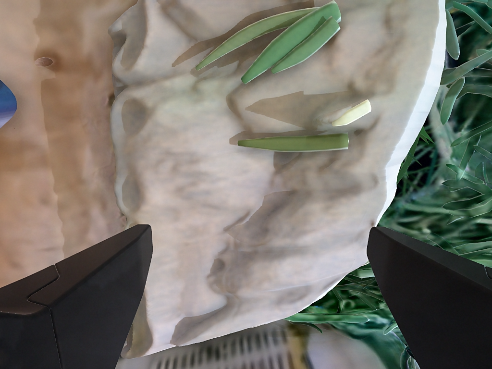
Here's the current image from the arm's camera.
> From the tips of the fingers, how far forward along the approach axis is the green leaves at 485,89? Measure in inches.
6.9 inches
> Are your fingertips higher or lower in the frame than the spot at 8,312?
Higher
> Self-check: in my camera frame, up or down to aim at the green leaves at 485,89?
Up
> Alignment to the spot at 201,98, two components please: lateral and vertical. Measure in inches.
0.8 inches to the left, then 1.6 inches up
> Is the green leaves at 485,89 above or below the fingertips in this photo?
Above
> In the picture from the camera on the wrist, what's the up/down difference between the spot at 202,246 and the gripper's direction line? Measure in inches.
1.1 inches down
